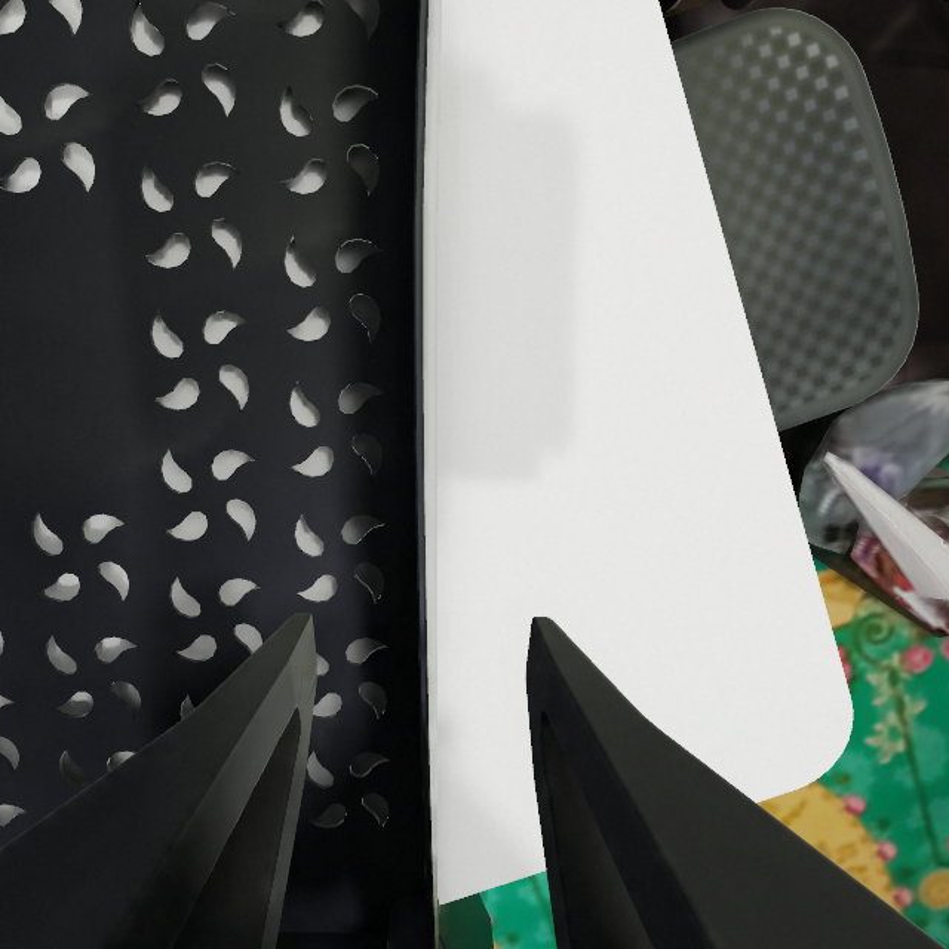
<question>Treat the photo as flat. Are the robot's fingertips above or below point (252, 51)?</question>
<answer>Below.</answer>
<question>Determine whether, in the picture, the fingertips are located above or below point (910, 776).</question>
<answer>Above.</answer>
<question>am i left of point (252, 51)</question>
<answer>No.</answer>
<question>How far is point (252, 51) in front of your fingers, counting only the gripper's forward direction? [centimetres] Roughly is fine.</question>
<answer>10 cm.</answer>
